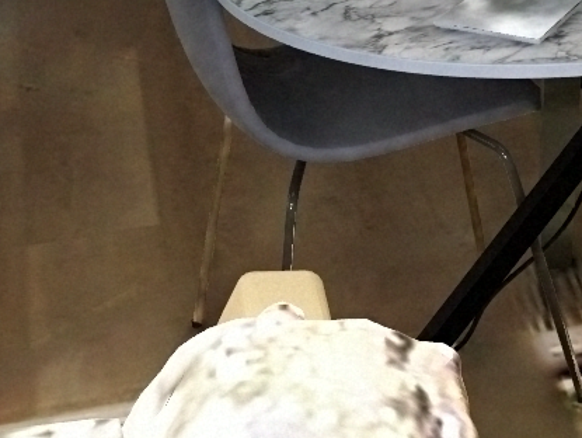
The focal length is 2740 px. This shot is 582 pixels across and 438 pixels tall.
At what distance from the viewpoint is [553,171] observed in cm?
379.7

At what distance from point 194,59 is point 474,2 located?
0.54 m

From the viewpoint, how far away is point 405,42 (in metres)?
3.34

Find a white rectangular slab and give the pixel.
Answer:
(536, 14)

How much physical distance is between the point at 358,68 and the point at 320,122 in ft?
0.59

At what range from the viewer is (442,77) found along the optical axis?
154.93 inches

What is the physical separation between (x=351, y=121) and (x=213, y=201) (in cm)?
41.6

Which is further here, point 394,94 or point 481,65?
point 394,94

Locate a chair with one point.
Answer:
(281, 113)

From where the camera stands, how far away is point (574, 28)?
331.3 cm

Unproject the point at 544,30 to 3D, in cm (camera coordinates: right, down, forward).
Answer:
(30.6, -22.7, 328.8)

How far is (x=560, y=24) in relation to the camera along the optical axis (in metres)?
3.32

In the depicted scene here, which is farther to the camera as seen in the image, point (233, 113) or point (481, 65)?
point (233, 113)

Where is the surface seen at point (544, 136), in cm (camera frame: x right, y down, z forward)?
(36.0, -11.6, 387.3)

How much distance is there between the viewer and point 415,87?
392.3 cm

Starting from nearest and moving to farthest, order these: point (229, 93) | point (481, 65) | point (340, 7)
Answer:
point (481, 65), point (340, 7), point (229, 93)

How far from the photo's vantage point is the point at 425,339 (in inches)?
153.58

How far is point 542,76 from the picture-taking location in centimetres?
323.9

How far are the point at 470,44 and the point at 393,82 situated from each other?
653mm
